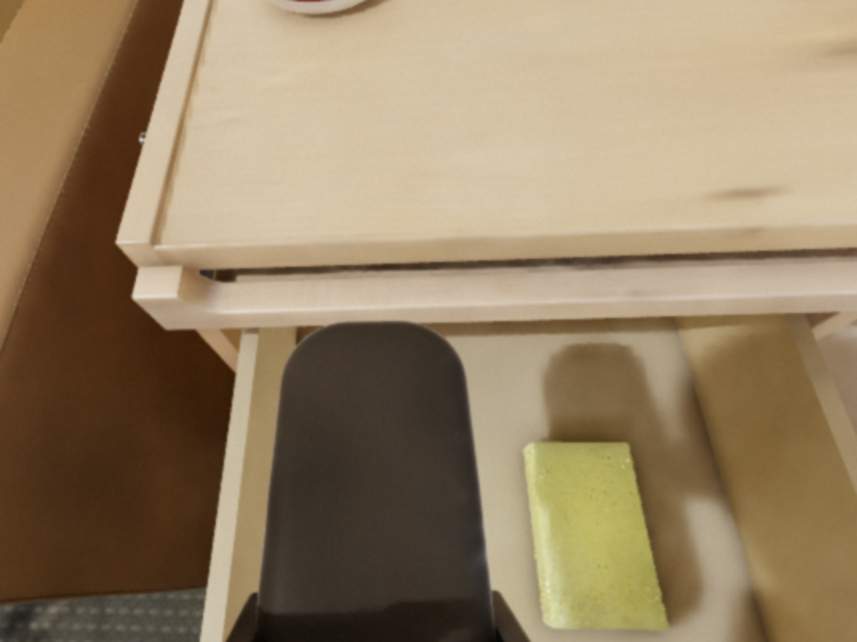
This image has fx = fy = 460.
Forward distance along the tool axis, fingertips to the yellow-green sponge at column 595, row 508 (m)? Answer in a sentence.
The approach depth from the fingertips to the yellow-green sponge at column 595, row 508 is about 0.168 m.

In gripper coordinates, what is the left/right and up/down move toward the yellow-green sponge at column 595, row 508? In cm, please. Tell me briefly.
It's 14.9 cm to the right and 1.0 cm down.

